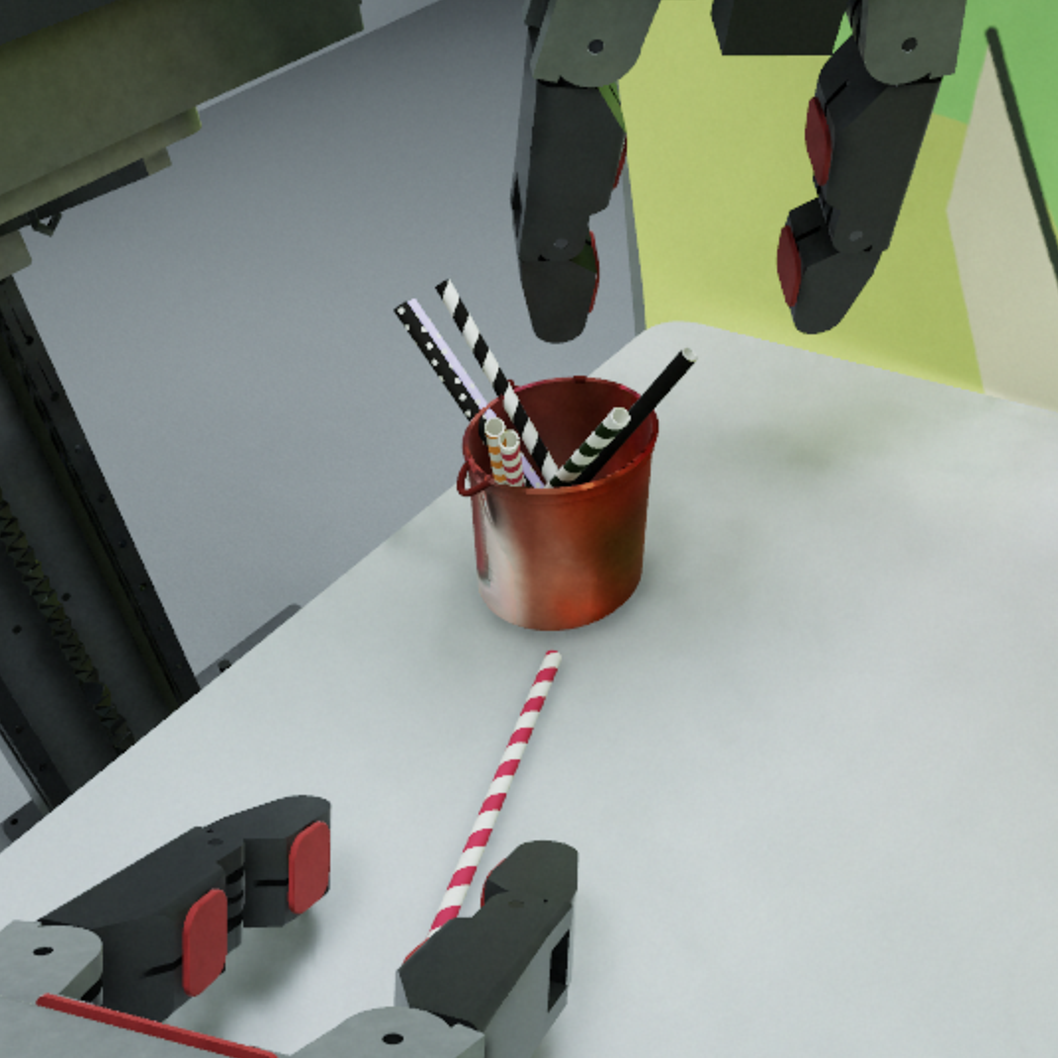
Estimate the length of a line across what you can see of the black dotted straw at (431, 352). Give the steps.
Real span ≈ 7.0 cm
Edges: (399, 304), (474, 415)
Span in pixels = √((474 - 399)² + (415 - 304)²) = 134 px
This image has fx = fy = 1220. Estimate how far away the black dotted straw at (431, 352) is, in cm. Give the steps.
Distance = focal length × real span / span in pixels = 1220 × 7.0 / 134 = 63.7 cm
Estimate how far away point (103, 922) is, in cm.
40.0
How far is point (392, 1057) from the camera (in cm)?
33.4
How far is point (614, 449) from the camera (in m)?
0.610
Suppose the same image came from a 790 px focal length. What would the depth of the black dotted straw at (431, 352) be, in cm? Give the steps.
Distance = focal length × real span / span in pixels = 790 × 7.0 / 134 = 41.3 cm
